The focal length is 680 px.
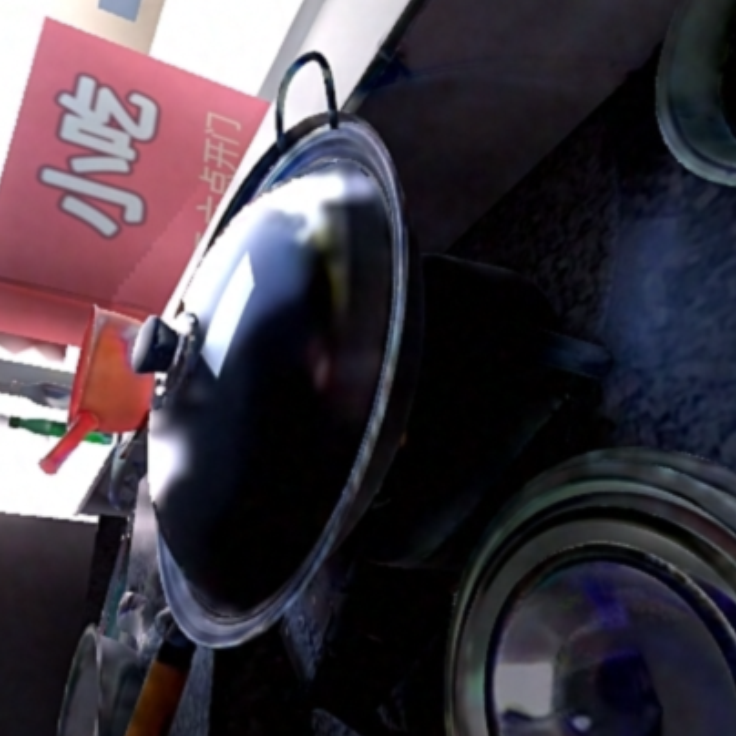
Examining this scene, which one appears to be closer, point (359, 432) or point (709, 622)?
point (709, 622)

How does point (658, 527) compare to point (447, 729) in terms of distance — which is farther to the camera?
point (447, 729)

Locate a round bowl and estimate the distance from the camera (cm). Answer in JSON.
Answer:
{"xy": [603, 642], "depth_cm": 37.0}

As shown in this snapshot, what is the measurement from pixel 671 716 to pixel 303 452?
0.715 feet

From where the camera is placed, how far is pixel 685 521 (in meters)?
0.31

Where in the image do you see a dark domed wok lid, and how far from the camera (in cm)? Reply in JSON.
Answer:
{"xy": [228, 412], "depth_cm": 38.4}

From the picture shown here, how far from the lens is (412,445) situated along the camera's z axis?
1.664 ft

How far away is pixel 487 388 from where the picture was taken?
0.44 m

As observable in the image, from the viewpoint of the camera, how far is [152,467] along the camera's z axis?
476 millimetres

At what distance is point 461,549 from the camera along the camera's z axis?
1.547 feet

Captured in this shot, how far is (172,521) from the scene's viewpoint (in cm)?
43.5

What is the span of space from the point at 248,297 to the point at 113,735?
0.59 m

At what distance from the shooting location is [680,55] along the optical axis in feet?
1.35

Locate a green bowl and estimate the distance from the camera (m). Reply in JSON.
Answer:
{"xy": [695, 73], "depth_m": 0.412}

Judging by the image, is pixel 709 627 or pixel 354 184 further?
pixel 354 184

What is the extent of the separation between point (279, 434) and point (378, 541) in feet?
0.54

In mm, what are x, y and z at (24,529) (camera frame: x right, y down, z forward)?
(-862, 405, 1654)

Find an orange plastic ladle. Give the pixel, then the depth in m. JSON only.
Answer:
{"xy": [106, 379], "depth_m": 0.955}

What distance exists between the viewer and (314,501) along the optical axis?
1.171 ft

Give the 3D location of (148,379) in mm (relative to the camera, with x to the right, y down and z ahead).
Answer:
(-324, 18, 990)

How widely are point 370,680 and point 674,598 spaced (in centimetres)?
29.9
